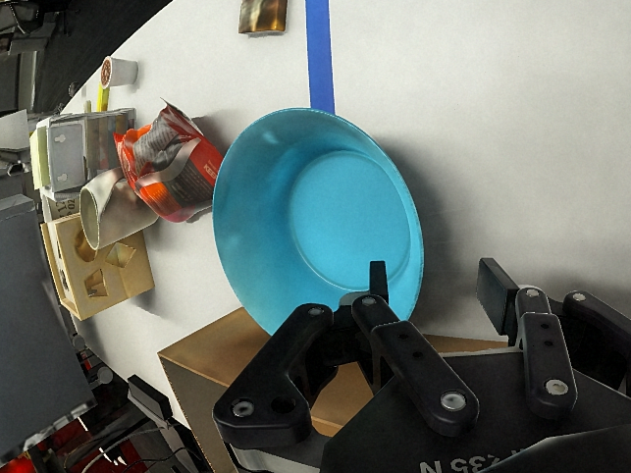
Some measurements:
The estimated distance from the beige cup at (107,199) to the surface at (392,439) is 0.42 m.
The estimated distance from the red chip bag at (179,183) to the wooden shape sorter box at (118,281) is 0.25 m.
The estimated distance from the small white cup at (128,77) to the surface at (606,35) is 0.55 m.
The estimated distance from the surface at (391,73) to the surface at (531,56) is 0.10 m.
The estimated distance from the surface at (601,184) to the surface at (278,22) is 0.28 m.
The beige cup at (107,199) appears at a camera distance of 0.37 m.
